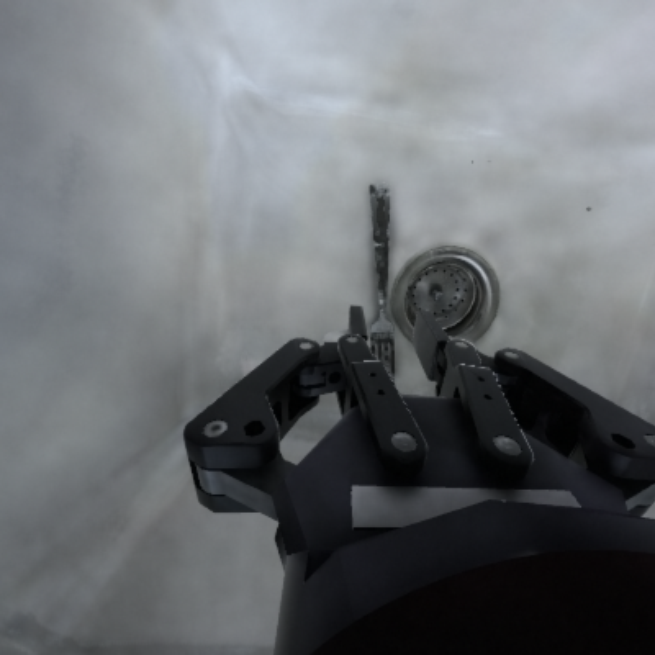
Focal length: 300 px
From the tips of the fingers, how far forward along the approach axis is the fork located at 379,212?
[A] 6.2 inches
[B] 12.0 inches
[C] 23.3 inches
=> [A] 6.2 inches
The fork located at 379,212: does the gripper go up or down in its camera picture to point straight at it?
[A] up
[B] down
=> [A] up
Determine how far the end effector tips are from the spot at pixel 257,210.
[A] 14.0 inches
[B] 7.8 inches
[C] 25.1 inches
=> [B] 7.8 inches
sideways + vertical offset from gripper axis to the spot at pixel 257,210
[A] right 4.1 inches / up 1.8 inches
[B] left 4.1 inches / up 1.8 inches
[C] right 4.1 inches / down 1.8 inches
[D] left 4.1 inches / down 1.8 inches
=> [B] left 4.1 inches / up 1.8 inches
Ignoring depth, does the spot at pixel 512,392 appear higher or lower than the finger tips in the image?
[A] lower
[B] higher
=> [A] lower
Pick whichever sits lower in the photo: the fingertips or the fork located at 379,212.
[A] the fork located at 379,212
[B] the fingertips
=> [B] the fingertips
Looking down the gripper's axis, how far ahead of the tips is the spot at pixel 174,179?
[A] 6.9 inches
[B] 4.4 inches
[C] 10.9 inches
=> [B] 4.4 inches
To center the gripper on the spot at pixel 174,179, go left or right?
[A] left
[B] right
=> [A] left
